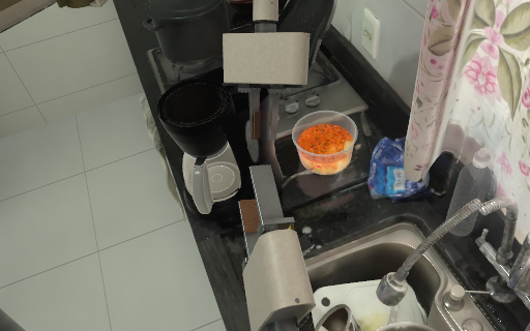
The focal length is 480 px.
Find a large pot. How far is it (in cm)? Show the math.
Position in the image: (183, 38)
Edges: (159, 44), (229, 28)
Span in the image = √((229 − 159)² + (44 − 28)²) = 72 px
Real span ≈ 22.1 cm
Depth = focal length × real span / span in the image = 480 × 22.1 / 72 = 147.3 cm
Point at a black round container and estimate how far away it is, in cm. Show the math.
Position in the image: (196, 103)
Edges: (163, 114), (223, 94)
Span in the image = √((223 − 163)² + (114 − 94)²) = 63 px
Real span ≈ 12.9 cm
Depth = focal length × real span / span in the image = 480 × 12.9 / 63 = 98.3 cm
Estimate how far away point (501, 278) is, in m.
0.937
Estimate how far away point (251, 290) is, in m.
0.579
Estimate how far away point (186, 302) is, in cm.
203.6
